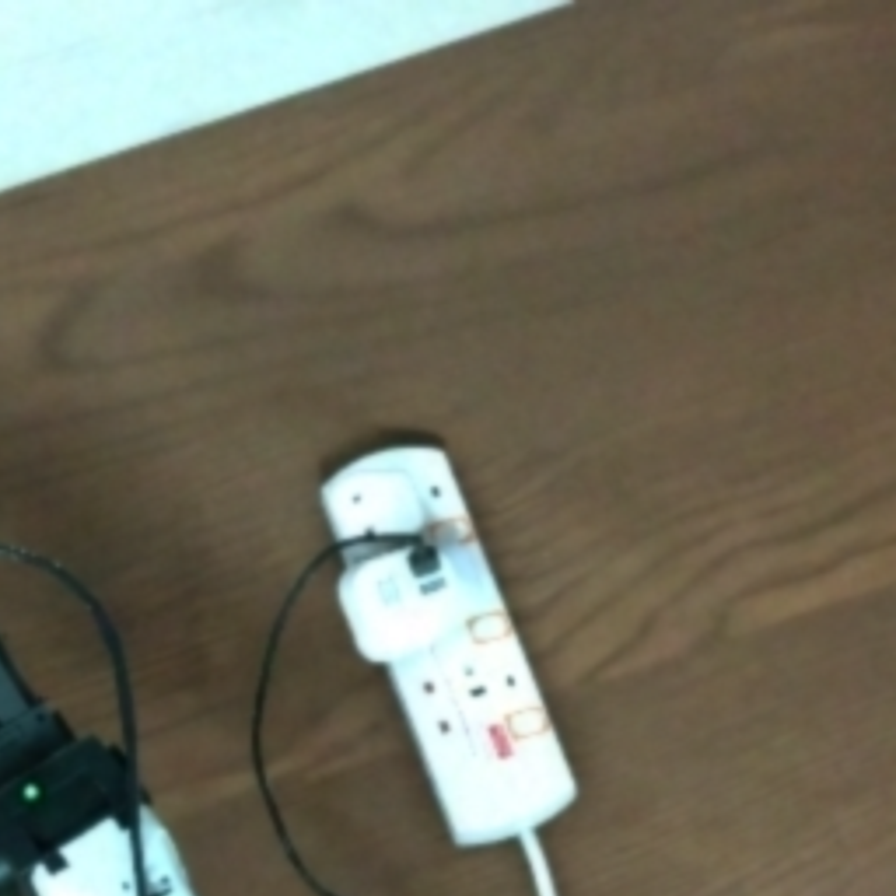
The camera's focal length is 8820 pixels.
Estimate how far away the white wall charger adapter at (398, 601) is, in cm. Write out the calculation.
Physical size ~ 6.9 cm
Edge pixels: (347, 622), (475, 571)
Size in the image = sqrt((475 - 347)**2 + (622 - 571)**2) = 138 px
Distance from the camera = focal length * physical size / size in the image = 8820 * 6.9 / 138 = 441.0 cm
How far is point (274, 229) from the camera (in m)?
4.530
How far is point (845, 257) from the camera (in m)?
4.515
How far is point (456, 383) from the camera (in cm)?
450.3
